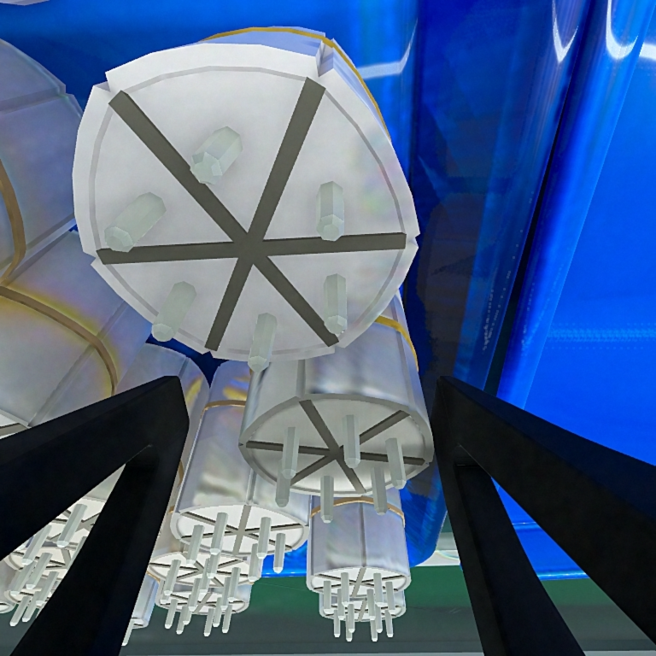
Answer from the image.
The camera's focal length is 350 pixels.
Prompt: How much larger is the depth of the spot at column 193, row 411 than that of the spot at column 376, row 393?
1. 6.1 cm
2. 13.4 cm
Response: 1.

Prompt: Given the spot at column 16, row 238 and the spot at column 201, row 483, return the one farther from the camera.
1. the spot at column 201, row 483
2. the spot at column 16, row 238
Response: 1.

Prompt: What's the camera depth reading for the spot at column 422, row 286?
1. 73.5 cm
2. 20.4 cm
3. 38.7 cm
4. 10.7 cm
Response: 4.

